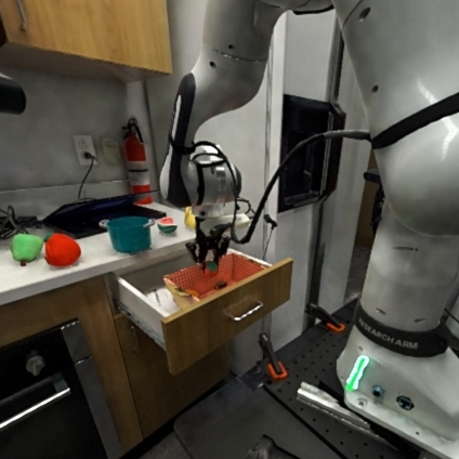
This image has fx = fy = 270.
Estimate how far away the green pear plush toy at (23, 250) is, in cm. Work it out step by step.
True size ≈ 7.7 cm
Edge pixels: (18, 261), (32, 234)
Apparent size = √((32 - 18)² + (261 - 234)²) = 30 px
Distance from the camera = focal length · true size / apparent size = 270 · 7.7 / 30 = 69.3 cm
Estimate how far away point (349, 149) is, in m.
1.213
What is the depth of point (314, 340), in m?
0.639
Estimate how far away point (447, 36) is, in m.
0.250
